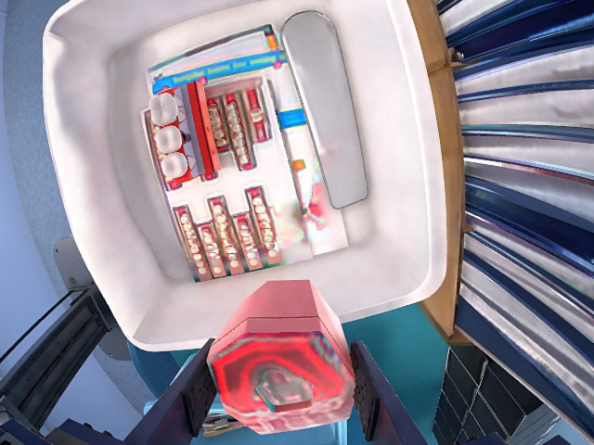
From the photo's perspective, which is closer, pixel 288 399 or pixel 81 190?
pixel 288 399

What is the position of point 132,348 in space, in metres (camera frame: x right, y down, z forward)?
(-0.247, 0.188, 0.326)

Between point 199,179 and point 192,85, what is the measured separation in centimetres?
9.4

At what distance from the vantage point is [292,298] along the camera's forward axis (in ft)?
0.403

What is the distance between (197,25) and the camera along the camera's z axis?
220mm

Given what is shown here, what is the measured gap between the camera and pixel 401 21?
0.473 ft

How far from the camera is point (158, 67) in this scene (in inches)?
8.97

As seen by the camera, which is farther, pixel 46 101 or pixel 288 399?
pixel 46 101

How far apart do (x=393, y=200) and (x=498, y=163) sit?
0.102m

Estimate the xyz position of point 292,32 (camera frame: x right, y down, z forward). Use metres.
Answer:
(-0.004, -0.186, 0.223)

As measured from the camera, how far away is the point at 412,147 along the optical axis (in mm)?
183

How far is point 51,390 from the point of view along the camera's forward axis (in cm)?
40.2

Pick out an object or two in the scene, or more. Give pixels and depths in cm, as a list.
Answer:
- blue binder [561,295]: 9.9 cm
- red dental model [302,338]: 10.1 cm
- gray case [317,94]: 24.3 cm
- dental tooth sample card [232,230]: 27.9 cm
- leaflet [315,203]: 28.0 cm

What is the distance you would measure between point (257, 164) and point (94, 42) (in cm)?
22.7

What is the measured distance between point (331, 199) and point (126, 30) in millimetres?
285

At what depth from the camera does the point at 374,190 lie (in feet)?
0.886

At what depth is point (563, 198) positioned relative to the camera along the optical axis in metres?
0.095
